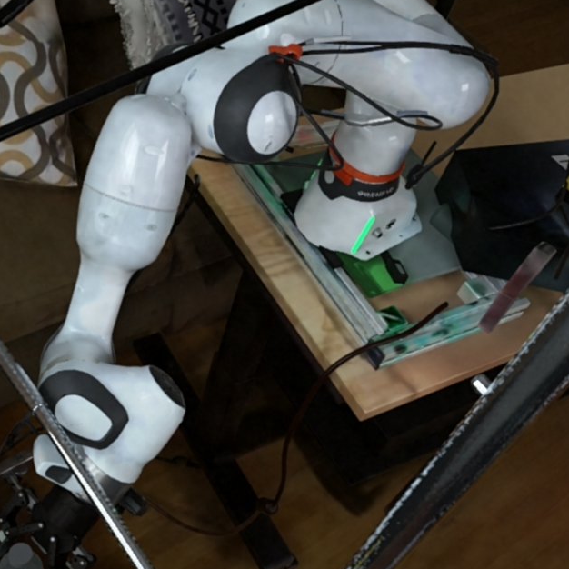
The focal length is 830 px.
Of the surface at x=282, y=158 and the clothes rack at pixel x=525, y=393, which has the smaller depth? clothes rack at pixel x=525, y=393
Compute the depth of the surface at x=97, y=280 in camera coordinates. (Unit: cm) 102.9
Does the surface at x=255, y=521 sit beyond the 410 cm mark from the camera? nope
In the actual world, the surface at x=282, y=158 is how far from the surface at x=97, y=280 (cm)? 59.6
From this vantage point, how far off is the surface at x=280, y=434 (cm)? 201.6
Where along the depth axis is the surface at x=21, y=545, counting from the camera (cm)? 102.2
